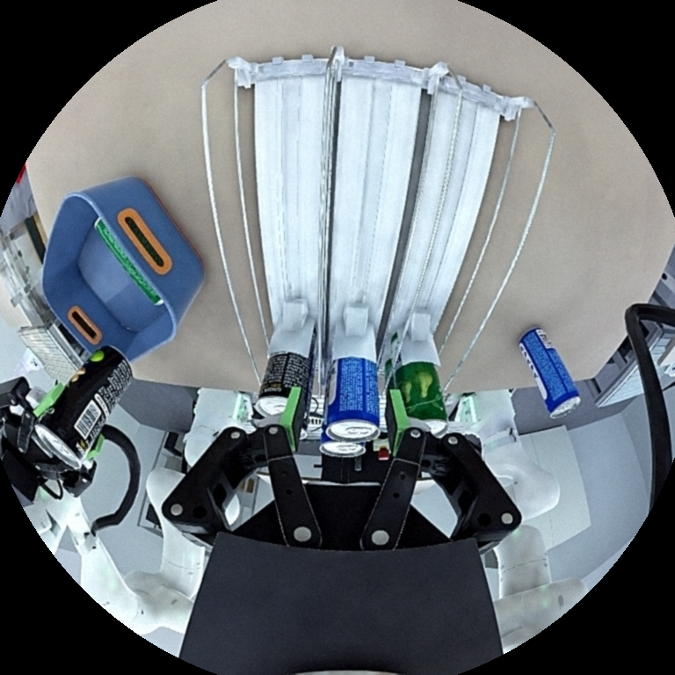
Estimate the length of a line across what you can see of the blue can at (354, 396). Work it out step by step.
Actual size ≈ 9.0 cm
Edges: (351, 442), (358, 357)
Size in the image = √((358 − 351)² + (442 − 357)²) = 85 px
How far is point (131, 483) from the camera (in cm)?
23.7
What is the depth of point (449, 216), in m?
0.200
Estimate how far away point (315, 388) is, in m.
0.430
